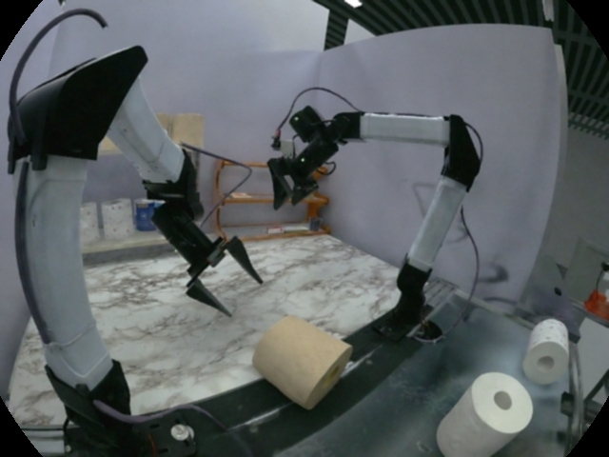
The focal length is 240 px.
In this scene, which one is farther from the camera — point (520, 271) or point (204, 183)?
point (204, 183)

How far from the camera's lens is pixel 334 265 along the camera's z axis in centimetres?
79.0

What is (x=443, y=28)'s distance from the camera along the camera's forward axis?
0.537 m

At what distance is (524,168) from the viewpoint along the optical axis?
466 mm

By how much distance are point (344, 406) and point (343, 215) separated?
2.772 ft

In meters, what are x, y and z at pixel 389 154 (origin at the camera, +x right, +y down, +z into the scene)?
(0.322, -0.279, 0.838)

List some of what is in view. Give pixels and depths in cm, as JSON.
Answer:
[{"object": "white flowered paper roll", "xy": [541, 342], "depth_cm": 26.9}, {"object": "beige paper towel roll", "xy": [304, 359], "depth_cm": 28.2}]

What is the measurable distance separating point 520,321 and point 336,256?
0.686 metres

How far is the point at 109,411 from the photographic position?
0.117 meters

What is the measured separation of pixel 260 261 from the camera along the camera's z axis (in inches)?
29.84

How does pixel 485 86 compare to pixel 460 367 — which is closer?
pixel 460 367

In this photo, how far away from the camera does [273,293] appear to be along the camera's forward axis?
1.938 feet

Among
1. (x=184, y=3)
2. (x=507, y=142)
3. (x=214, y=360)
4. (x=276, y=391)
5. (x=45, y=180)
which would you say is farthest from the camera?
(x=184, y=3)

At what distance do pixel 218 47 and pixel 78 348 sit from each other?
1.037 m

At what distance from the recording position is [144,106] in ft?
0.656

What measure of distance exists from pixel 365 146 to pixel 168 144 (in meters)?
0.804

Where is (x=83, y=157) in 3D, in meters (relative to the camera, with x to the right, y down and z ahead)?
(-0.170, -0.054, 0.122)

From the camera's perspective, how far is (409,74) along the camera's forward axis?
0.701 meters
